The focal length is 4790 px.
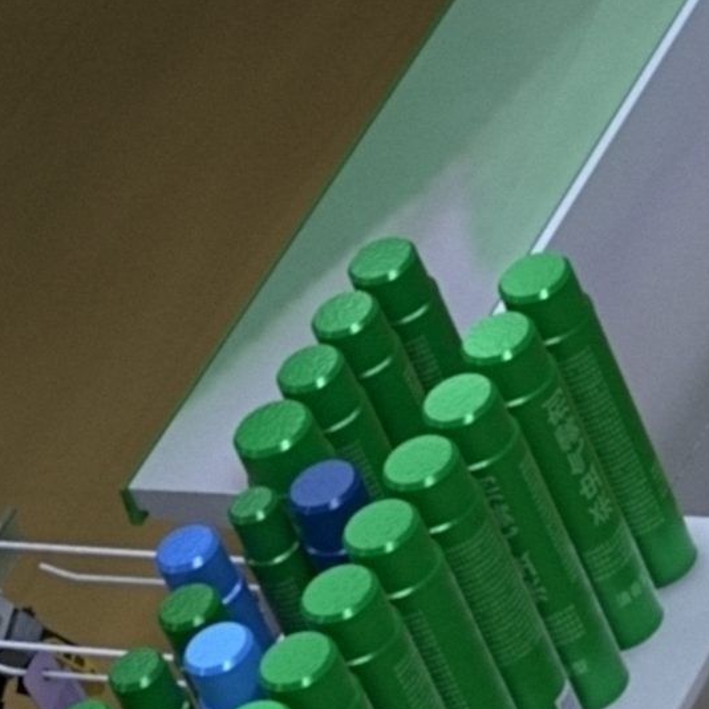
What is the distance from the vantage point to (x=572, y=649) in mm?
3375

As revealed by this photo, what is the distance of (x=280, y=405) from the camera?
10.971 ft

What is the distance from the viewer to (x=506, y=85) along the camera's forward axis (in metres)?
4.088

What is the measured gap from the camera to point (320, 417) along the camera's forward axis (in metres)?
3.365

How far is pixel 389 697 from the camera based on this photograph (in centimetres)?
317.7

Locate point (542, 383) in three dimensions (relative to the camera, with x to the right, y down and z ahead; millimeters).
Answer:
(130, 20, 3319)

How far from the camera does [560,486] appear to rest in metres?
3.360

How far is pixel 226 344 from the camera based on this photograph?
155.10 inches

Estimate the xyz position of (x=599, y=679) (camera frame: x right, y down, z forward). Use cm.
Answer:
(17.4, 23.1, 339.5)

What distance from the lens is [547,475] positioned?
3354 millimetres

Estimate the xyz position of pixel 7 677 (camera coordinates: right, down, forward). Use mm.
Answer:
(-282, 263, 3900)

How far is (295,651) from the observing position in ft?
10.252
